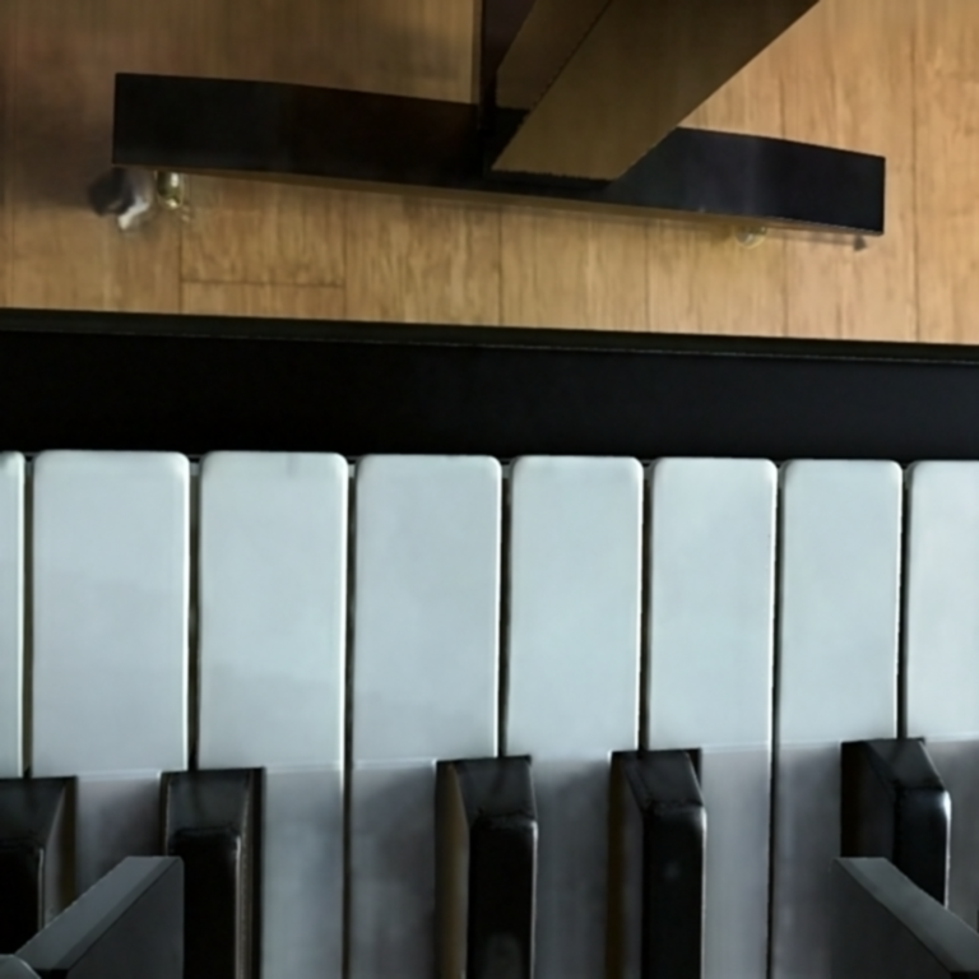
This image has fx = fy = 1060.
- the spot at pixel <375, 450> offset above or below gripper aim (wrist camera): Up 6.7 cm.
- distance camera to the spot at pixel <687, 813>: 16.4 cm.
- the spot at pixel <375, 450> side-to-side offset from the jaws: Left 2.2 cm.
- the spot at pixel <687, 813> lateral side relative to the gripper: Right.
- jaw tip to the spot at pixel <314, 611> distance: 5.1 cm.
